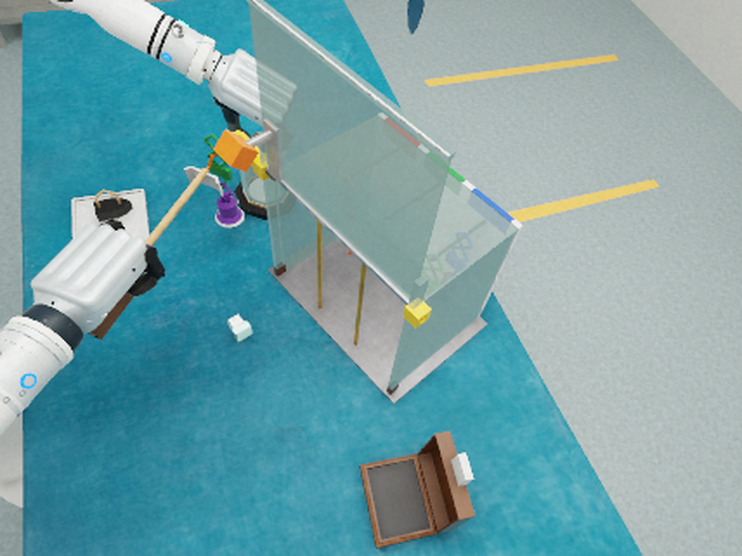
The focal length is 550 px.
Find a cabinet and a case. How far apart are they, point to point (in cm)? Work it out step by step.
Cabinet: at (410, 208), depth ~ 47.9 cm
Case: at (397, 523), depth ~ 66.7 cm
Gap across the image ~ 35.5 cm
Depth gap = 66.7 - 47.9 = 18.8 cm
Distance = sqrt(gap across the image**2 + depth gap**2) = sqrt(35.5**2 + 18.8**2) = 40.2 cm
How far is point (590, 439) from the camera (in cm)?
152.7
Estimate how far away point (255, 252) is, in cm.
87.4
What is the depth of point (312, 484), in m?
0.690
